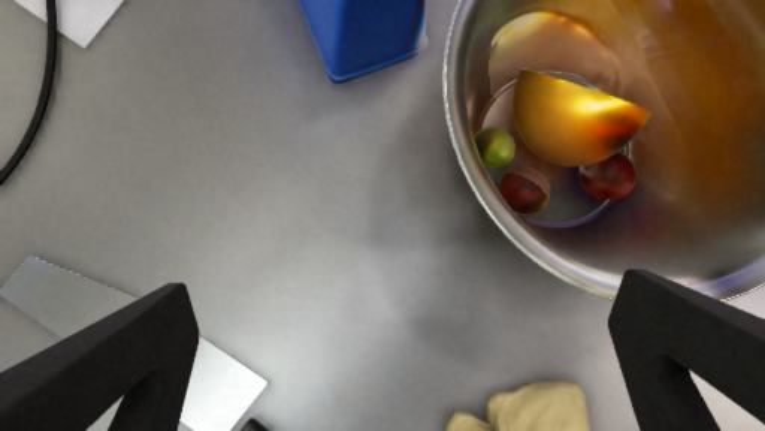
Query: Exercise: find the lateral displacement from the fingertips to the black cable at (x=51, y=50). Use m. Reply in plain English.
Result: Laterally, the black cable at (x=51, y=50) lies away from the gripper tips by 0.200 metres to the left.
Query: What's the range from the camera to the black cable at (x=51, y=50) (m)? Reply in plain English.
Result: The range from the camera to the black cable at (x=51, y=50) is 0.274 metres.
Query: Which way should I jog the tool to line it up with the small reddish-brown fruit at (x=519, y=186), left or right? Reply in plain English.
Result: Relative to the gripper, the small reddish-brown fruit at (x=519, y=186) is on the right.
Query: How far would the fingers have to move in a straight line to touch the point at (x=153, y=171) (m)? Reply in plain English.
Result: Distance from the fingertips to the point at (x=153, y=171): 0.241 metres.
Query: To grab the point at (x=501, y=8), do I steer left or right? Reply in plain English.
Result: Compared with the jaws, the point at (x=501, y=8) is off to the right.
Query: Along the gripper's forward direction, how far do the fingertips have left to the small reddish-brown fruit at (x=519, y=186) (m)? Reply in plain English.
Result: Measured along the approach axis, the fingertips are short of the small reddish-brown fruit at (x=519, y=186) by 0.165 metres.
